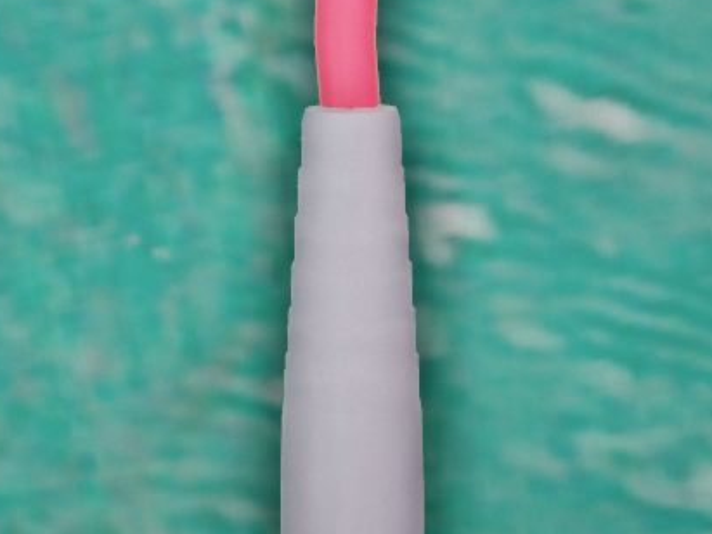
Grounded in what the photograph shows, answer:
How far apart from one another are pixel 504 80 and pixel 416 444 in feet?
0.079

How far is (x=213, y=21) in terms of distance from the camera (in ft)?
0.273

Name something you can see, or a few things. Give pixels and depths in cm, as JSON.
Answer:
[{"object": "multimeter probe", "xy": [342, 195], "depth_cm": 7.8}]

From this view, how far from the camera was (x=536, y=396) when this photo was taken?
8.9 centimetres

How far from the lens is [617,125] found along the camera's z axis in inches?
3.34

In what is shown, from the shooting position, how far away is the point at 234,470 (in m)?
0.091

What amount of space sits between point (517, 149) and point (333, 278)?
1.6cm

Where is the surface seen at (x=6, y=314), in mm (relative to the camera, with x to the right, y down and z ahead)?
(-24, 3, 88)

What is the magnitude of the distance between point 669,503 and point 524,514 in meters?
0.010

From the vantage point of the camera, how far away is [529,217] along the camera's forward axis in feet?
0.283

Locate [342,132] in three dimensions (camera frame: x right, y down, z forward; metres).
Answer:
(-0.001, -0.008, 0.077)

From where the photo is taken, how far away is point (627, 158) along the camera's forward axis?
8.5cm

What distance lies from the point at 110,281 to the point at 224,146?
0.48 inches

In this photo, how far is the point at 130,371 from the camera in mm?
89

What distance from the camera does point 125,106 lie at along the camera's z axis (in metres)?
0.085
